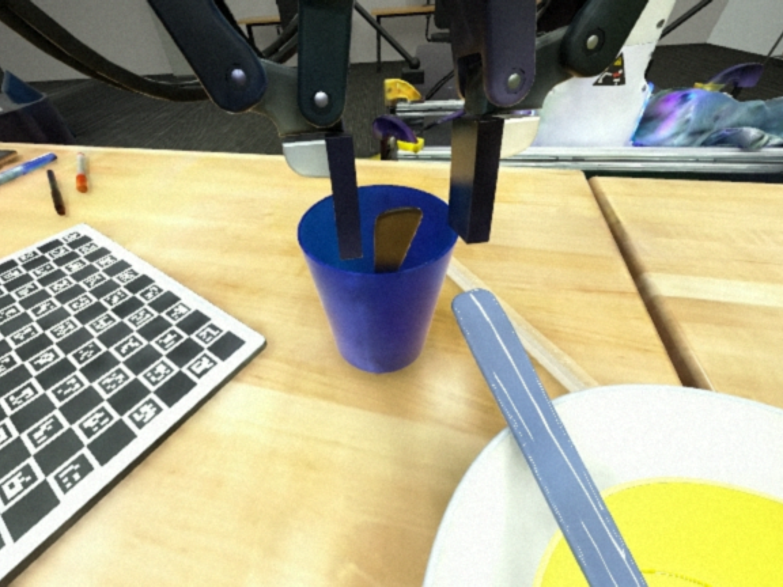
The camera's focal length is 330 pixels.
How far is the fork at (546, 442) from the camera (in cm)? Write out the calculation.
Real span ≈ 1.6 cm
Endpoints: (523, 455), (568, 432)
Span in pixels = √((568 - 523)² + (455 - 432)²) = 51 px
Distance = focal length · real span / span in pixels = 330 · 1.6 / 51 = 10.4 cm
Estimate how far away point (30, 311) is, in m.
0.27
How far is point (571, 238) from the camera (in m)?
0.31
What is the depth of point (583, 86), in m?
0.46
